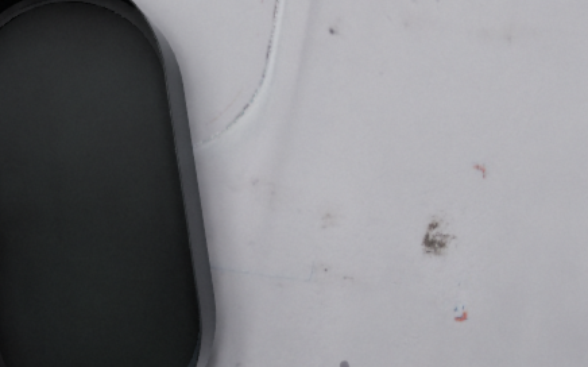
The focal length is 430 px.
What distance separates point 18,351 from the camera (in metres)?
0.298

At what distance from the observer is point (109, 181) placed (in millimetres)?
301

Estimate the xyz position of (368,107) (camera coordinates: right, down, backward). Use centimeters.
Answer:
(5.3, -5.0, -28.9)

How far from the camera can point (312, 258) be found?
28.5cm

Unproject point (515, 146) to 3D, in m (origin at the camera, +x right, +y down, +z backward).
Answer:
(0.151, -0.024, -0.276)

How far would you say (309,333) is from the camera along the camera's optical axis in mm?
281

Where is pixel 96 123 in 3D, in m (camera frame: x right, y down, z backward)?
(-0.126, -0.038, -0.305)

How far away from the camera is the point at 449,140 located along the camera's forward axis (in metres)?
0.281

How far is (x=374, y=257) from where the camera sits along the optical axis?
0.921 ft

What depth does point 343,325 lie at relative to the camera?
0.279 metres

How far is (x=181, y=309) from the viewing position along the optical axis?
0.946 feet

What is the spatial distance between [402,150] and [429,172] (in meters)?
0.023

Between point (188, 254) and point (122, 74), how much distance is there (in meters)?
0.126

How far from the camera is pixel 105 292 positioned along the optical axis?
295 mm
